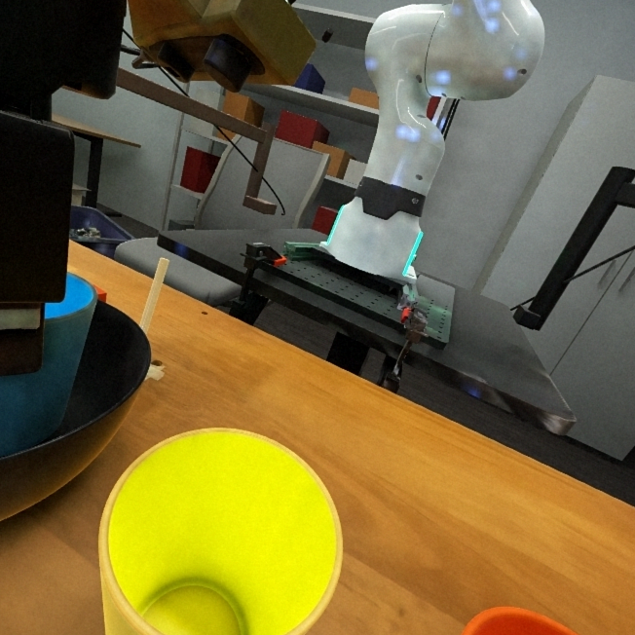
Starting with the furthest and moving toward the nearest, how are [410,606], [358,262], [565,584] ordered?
[358,262]
[565,584]
[410,606]

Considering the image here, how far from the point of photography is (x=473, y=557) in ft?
0.78

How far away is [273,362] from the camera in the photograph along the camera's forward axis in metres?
0.38

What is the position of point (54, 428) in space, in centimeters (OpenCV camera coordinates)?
(-14.8, 6.2, 19.1)

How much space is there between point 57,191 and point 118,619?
0.12 metres

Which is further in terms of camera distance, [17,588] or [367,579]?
[367,579]

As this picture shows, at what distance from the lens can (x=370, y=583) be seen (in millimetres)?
198

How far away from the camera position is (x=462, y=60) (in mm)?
465

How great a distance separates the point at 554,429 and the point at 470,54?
0.47m

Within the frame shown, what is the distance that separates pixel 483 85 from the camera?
0.47 metres

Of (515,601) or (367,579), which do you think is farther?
(515,601)

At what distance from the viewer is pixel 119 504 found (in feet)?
0.36

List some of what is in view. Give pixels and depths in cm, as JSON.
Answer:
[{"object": "stick", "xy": [159, 274], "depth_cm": 27.9}, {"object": "yellow cup", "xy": [200, 583], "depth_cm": 16.6}]

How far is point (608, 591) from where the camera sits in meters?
0.25

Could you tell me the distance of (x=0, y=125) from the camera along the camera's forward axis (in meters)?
0.09

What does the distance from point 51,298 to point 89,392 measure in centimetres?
14.4

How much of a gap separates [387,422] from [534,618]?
0.23 metres

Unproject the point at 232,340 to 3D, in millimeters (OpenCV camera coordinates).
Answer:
(-98, 25, 394)
